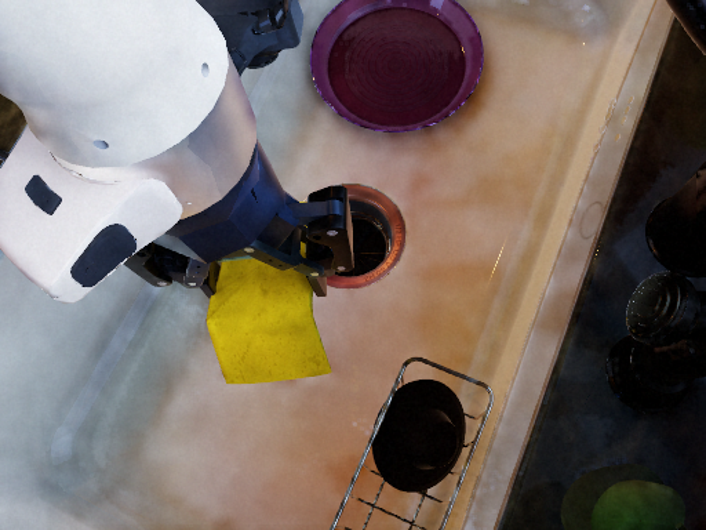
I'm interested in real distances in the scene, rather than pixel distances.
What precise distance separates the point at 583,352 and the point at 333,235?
0.571 ft

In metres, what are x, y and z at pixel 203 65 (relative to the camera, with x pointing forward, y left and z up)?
(0.275, 0.059, 0.078)

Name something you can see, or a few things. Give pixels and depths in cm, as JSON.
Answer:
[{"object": "dark round container", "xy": [426, 445], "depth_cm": 49.8}, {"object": "purple plate", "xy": [352, 73], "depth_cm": 77.3}]

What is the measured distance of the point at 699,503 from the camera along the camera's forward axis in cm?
40.0

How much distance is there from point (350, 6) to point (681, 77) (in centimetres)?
40.7

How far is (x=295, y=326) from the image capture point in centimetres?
46.1

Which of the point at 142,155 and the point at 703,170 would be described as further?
the point at 703,170

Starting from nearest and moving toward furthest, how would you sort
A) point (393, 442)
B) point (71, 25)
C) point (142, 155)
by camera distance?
point (71, 25)
point (142, 155)
point (393, 442)

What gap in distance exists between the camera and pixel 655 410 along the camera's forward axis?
41.5cm

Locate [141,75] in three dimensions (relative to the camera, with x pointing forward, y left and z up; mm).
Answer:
(243, 73, 66)

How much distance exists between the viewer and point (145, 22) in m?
0.23

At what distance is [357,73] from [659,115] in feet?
1.21

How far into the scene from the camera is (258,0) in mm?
364

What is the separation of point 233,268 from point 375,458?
0.561 feet

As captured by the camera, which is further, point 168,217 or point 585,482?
point 585,482

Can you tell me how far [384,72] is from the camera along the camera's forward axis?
0.77 metres

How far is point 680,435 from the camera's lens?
16.28 inches

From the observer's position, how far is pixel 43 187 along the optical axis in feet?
0.97
